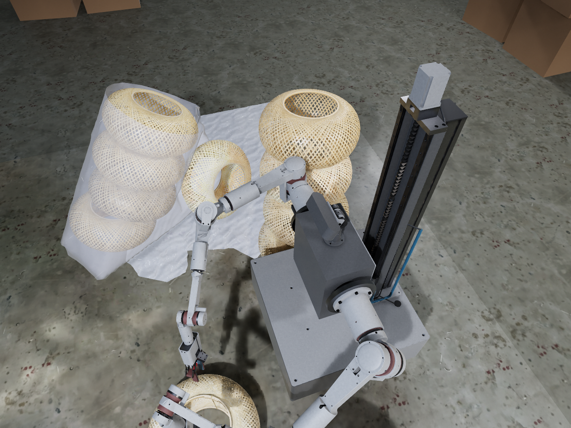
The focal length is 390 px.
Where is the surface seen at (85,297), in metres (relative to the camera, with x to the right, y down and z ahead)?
(-1.028, 0.430, 2.013)

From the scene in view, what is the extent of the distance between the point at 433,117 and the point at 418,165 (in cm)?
12.3

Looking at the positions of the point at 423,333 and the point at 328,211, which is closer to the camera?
the point at 328,211

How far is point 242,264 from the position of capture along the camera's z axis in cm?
215.2

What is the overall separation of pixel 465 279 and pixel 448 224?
0.374 metres

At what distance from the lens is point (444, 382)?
177.3 centimetres

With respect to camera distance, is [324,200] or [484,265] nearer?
[324,200]

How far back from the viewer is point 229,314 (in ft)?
6.442

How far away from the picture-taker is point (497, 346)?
188.2 centimetres

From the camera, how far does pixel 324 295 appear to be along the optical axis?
1.234 meters

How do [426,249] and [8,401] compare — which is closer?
[8,401]

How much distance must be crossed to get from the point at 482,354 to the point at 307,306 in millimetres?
936

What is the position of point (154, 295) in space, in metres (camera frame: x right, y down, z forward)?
(-0.680, 0.421, 2.026)

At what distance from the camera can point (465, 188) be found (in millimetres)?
2539

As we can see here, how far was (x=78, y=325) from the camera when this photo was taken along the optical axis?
191.7cm

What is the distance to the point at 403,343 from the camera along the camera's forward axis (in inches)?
58.36

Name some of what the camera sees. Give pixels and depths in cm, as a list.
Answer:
- natural bamboo basket [210,192]: 208.4 cm
- stacked bamboo basket [305,125]: 150.0 cm
- white plastic sheet [162,256]: 214.2 cm
- bagged bamboo basket [173,121]: 175.8 cm

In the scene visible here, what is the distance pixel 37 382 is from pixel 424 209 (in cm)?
179.9
